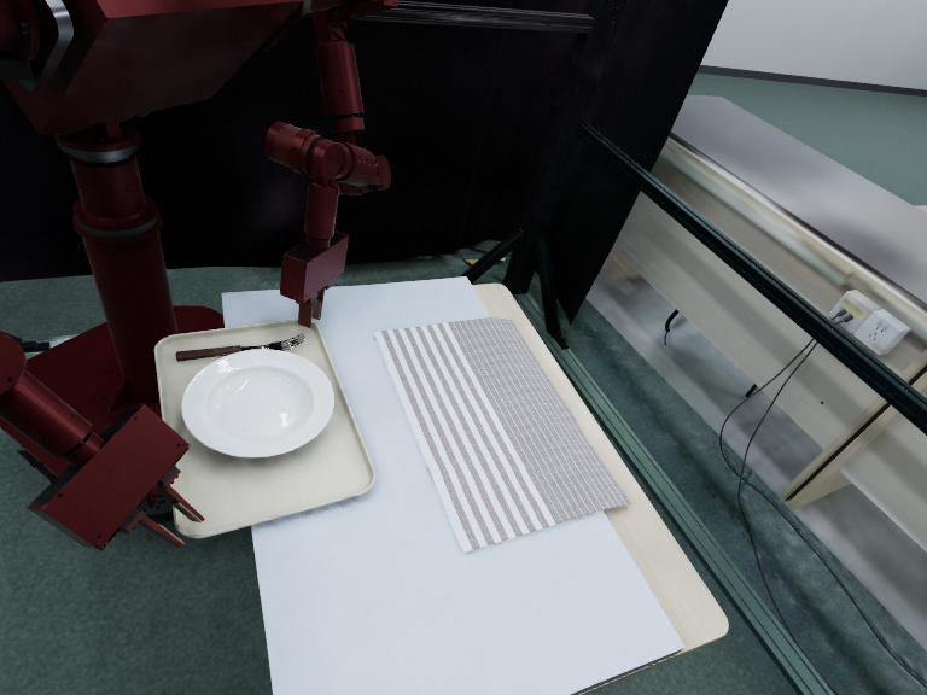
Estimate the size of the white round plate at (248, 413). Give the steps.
True span ≈ 21.2 cm
Edges: (182, 403), (334, 403)
Apparent span = 334 - 182 = 152 px
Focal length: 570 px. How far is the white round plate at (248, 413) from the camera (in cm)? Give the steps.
Distance = focal length × true span / apparent span = 570 × 21.2 / 152 = 79.5 cm
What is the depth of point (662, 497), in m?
1.71
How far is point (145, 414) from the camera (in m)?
0.65
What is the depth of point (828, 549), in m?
1.72
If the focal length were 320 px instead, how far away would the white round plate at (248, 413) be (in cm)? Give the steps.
Distance = focal length × true span / apparent span = 320 × 21.2 / 152 = 44.6 cm
